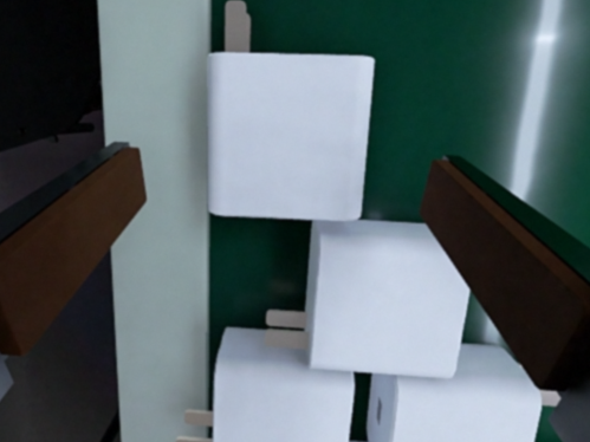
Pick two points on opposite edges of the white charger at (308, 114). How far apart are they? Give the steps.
Actual size ≈ 4.8 cm
Opposite edges: (208, 106), (368, 119)
Size in pixels = √((368 - 208)² + (119 - 106)²) = 161 px
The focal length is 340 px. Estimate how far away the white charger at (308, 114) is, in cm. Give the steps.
Distance from the camera = focal length × actual size / size in pixels = 340 × 4.8 / 161 = 10.1 cm
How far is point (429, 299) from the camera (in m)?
0.110
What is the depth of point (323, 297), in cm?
11.2
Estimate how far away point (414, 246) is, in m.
0.109
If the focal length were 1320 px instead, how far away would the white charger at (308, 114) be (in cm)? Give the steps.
Distance from the camera = focal length × actual size / size in pixels = 1320 × 4.8 / 161 = 39.4 cm
